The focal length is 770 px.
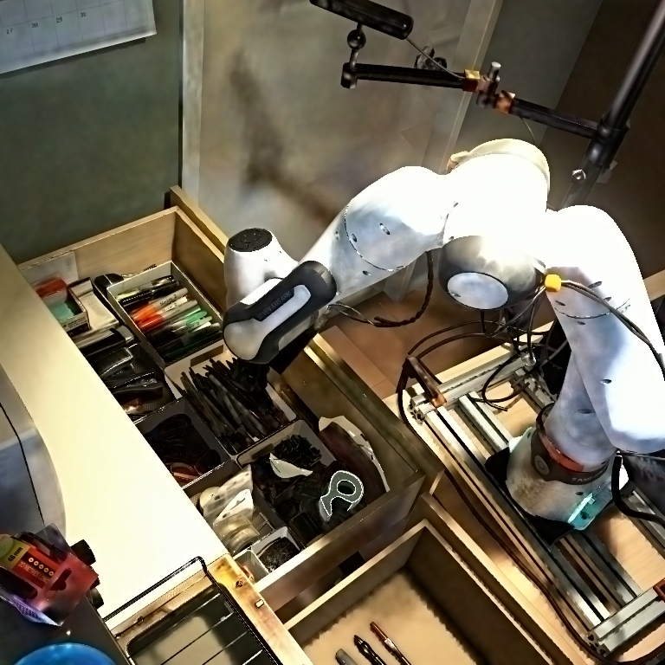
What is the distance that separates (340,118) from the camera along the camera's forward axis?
192.7 centimetres

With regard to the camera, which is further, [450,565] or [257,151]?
[257,151]

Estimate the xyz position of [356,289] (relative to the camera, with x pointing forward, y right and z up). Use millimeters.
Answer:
(1009, 31, 56)

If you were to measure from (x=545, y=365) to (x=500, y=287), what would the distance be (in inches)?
28.86

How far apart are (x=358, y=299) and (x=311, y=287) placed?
5.529 ft

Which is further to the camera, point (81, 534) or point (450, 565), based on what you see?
point (450, 565)

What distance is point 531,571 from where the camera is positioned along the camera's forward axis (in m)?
1.290

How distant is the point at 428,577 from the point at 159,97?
98.6 cm

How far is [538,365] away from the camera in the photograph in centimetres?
147.4

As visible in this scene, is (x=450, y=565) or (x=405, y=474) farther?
(x=405, y=474)

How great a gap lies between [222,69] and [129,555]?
986mm

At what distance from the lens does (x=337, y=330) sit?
8.533 ft

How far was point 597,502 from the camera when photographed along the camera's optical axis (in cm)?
130.9

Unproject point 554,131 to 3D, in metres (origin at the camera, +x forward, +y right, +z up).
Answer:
(2.565, 0.736, 0.667)

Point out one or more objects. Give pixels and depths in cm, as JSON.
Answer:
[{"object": "red packing tape holder", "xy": [22, 586], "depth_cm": 71.1}]

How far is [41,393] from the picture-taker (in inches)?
46.81

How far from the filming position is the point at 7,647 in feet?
2.345

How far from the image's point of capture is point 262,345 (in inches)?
43.41
